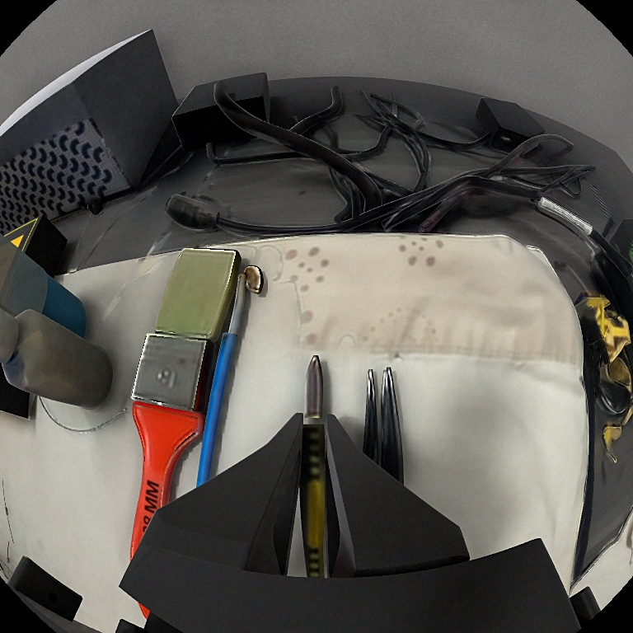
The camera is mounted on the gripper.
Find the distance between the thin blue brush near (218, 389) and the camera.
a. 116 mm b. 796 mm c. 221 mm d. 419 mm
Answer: a
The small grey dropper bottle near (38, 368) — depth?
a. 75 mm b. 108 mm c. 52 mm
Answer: a
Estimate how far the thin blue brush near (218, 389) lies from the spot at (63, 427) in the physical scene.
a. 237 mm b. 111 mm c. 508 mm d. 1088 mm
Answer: b
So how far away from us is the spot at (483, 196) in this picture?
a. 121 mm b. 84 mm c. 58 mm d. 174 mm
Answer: d
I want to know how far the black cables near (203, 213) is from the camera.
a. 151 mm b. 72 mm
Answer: a
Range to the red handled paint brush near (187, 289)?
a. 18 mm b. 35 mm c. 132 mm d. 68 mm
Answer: c
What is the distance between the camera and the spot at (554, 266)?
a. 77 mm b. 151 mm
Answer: b
